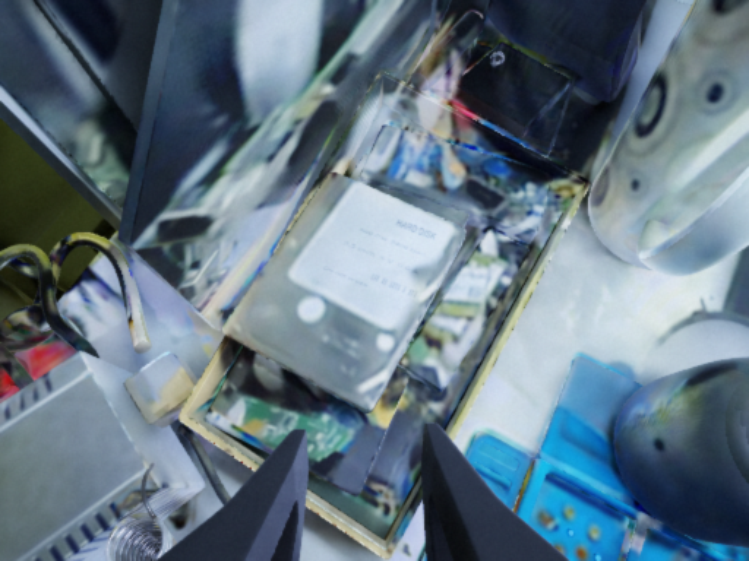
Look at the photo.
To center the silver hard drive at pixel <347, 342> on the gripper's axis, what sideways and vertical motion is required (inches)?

left by 0.3, then down by 0.8

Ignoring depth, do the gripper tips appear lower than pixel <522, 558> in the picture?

no

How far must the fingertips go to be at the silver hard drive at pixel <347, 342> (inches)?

3.1

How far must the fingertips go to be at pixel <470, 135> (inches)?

7.4

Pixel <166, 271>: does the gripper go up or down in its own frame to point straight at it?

up

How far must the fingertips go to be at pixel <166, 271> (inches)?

4.0

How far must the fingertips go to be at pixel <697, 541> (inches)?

6.5

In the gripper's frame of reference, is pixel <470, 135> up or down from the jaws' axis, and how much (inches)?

up by 1.7

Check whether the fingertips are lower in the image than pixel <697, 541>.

no

